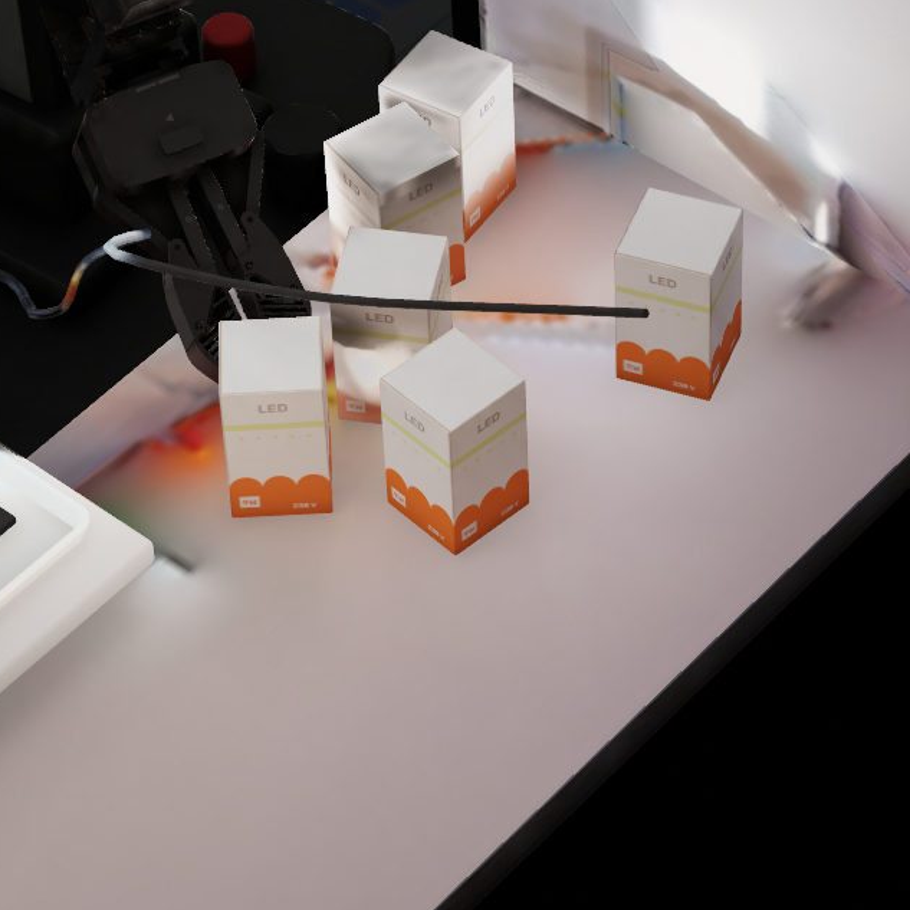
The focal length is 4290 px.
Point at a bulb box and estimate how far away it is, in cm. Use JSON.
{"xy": [695, 279], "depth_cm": 204.7}
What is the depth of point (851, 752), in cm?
265.7
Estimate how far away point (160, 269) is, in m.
2.05
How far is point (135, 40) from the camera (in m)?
2.09
